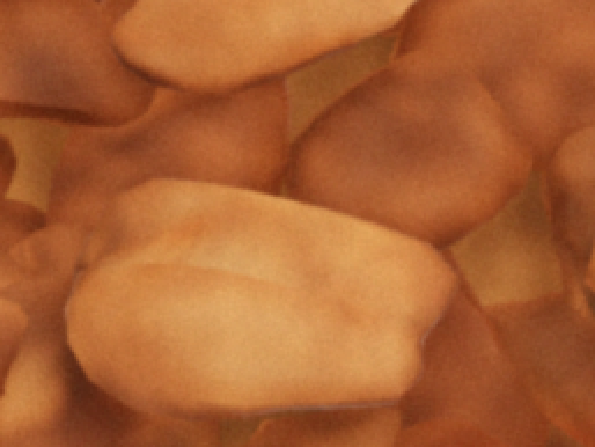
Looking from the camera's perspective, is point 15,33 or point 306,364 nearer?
point 306,364

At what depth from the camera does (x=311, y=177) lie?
33.7cm

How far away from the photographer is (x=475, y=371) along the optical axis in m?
0.335

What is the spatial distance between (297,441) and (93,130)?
3.8 cm

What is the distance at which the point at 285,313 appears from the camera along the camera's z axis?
0.320 metres

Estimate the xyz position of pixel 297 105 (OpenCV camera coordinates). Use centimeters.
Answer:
(0.0, -1.2, 35.3)

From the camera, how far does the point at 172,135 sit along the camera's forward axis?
33.8cm

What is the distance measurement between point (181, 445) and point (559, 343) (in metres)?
0.039

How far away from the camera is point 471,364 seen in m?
0.336

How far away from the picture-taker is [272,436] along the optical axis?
0.333 meters

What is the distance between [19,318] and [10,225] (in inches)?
0.63

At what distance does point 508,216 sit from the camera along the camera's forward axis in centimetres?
34.7

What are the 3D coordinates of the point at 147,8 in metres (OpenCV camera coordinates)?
(-0.015, -0.021, 0.335)

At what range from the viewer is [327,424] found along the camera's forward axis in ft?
1.094

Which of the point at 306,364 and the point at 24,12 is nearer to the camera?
the point at 306,364

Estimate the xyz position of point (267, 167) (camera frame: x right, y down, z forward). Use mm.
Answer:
(-3, -6, 341)

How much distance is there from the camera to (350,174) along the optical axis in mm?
335

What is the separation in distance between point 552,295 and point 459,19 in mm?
30

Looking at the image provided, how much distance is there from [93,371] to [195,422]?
1.4 cm
